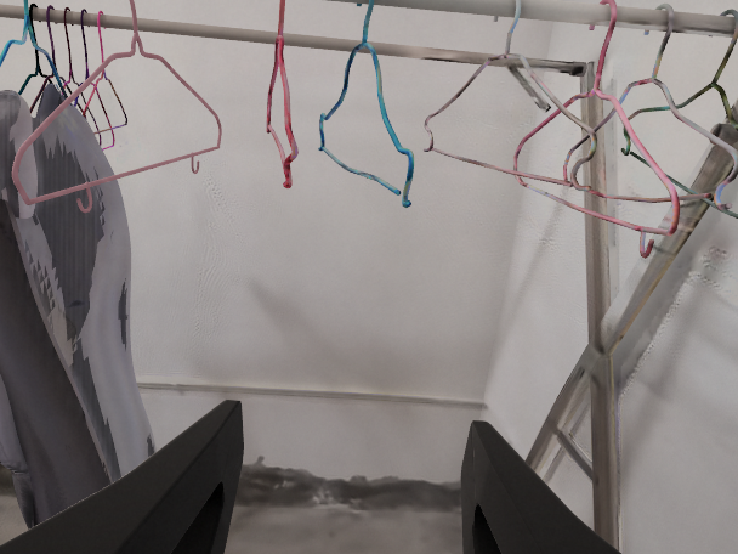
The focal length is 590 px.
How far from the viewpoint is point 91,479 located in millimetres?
603

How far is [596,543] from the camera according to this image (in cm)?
6.8

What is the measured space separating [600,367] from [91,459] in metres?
0.824

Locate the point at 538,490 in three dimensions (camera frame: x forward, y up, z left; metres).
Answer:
(0.080, -0.029, -0.023)

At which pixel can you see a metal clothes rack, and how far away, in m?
(600, 348), 1.035 m

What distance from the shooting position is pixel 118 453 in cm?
76.5

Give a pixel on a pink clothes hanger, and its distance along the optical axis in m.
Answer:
[73, 188], 0.542 m

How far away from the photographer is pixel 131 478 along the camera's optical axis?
0.073m

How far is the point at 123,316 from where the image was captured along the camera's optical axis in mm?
841

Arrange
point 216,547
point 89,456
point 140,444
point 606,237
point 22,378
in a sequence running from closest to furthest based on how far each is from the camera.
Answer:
point 216,547
point 22,378
point 89,456
point 140,444
point 606,237

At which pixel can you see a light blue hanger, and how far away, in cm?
(384, 114), 58.1 cm

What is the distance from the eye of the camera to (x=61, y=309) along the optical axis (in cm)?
61.2

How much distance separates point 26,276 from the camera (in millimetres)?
521

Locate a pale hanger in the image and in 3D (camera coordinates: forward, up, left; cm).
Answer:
(510, 55), at (65.0, 23.5, -15.0)

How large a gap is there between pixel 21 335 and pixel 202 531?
51.8 centimetres

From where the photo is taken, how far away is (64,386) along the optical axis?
562 millimetres

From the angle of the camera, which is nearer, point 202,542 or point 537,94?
point 202,542

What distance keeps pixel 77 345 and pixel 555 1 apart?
0.646 m

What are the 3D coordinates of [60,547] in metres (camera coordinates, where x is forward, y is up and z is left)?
(0.058, -0.028, 0.031)

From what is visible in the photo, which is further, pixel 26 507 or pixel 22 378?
pixel 26 507

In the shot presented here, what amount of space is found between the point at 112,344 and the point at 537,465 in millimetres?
908
